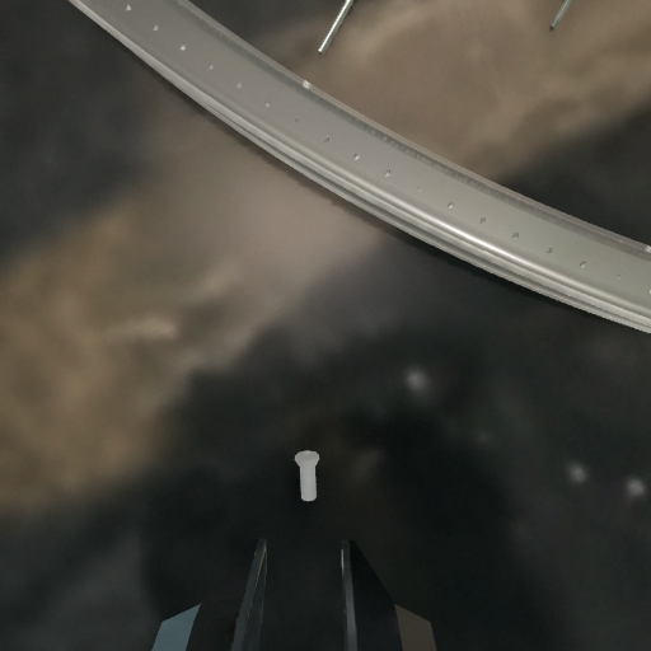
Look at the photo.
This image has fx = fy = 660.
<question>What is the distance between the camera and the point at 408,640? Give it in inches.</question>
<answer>about 3.7 inches</answer>
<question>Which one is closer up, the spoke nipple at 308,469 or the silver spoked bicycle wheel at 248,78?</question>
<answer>the silver spoked bicycle wheel</answer>
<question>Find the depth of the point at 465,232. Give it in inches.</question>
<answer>about 3.7 inches</answer>
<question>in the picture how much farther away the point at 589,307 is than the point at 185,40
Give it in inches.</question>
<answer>about 0.9 inches</answer>
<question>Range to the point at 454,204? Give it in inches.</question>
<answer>about 3.7 inches</answer>
